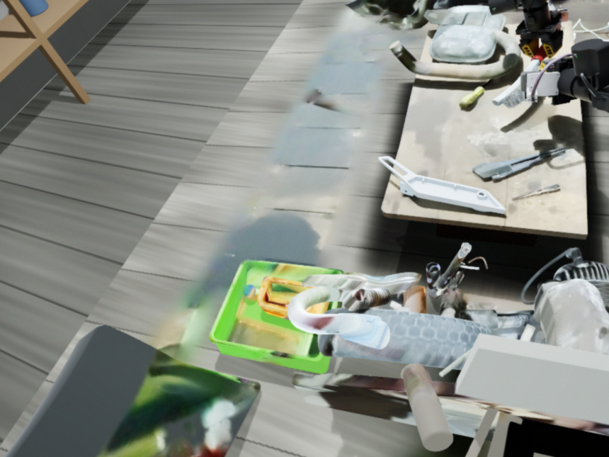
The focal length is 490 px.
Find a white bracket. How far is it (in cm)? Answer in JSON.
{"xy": [410, 182], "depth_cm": 120.8}
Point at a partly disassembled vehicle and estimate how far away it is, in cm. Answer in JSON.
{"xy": [394, 341], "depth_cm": 90.3}
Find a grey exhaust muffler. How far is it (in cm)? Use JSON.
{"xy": [474, 34], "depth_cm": 142.2}
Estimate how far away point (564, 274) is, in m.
1.038
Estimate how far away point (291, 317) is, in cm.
82.2
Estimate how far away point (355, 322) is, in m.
0.729
